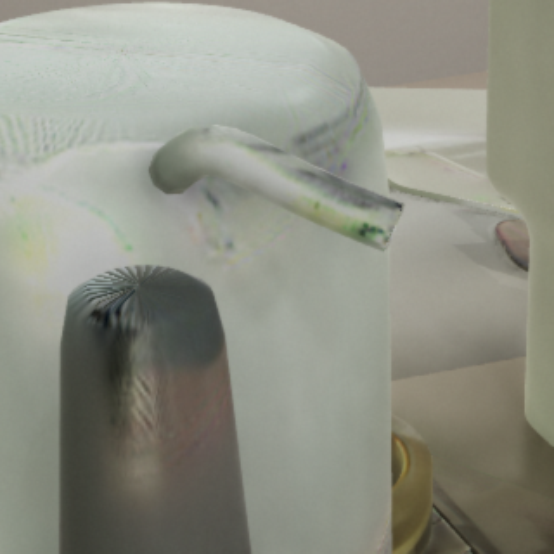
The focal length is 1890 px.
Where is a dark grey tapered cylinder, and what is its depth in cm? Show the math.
Pixel: (151, 357)
Opposite edges: (58, 409), (233, 409)
Apparent span = 233 - 58 = 175 px
Physical span ~ 3.4 cm
Depth = focal length * physical span / apparent span = 1890 * 3.4 / 175 = 36.7 cm
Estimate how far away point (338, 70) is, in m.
0.45
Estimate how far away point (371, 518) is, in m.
0.47
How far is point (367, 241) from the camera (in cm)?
38.9
